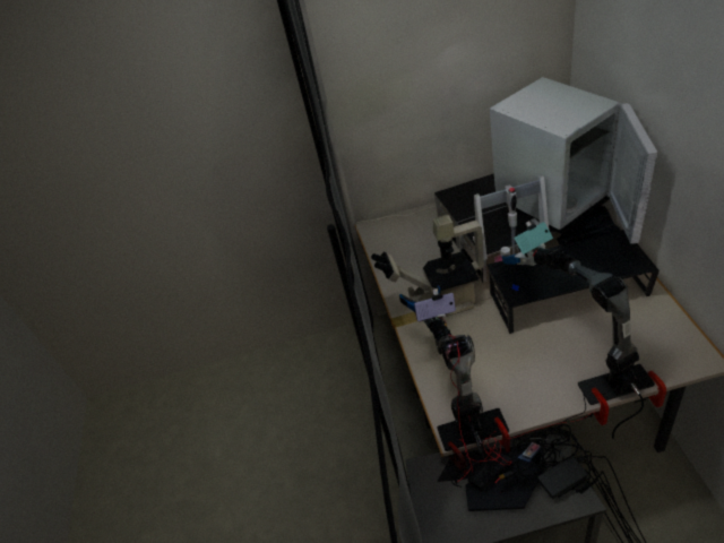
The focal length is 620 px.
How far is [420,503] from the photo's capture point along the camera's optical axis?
2124 millimetres

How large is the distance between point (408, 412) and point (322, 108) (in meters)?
1.564

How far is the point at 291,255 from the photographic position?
3212 millimetres

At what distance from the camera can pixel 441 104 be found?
2.810 metres

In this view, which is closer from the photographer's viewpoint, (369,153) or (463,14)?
(463,14)

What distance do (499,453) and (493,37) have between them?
5.600 ft

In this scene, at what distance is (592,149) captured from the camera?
2.582m

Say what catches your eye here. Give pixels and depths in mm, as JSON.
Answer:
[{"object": "dark flat panel", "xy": [516, 498], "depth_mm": 2065}, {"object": "side table", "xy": [457, 526], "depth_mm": 2047}, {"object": "beige microscope", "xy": [433, 276], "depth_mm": 2524}, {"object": "white incubator", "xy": [558, 121], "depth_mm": 2359}, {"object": "black sheet", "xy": [593, 224], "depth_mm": 2609}]

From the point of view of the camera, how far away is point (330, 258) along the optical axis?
328.5 cm

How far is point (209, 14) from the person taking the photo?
234.3 centimetres

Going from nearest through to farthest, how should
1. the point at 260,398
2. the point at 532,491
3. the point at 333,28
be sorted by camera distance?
the point at 532,491
the point at 333,28
the point at 260,398

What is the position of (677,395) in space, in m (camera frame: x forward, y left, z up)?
(2.477, -1.261, -0.496)

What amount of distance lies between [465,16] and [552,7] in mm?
385

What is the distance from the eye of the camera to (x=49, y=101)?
243.2cm

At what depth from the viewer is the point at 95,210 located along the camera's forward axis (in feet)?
9.182

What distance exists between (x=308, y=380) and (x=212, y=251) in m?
0.896

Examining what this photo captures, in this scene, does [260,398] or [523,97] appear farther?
[260,398]

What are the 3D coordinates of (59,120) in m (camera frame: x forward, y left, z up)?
(2.491, 1.218, 0.608)
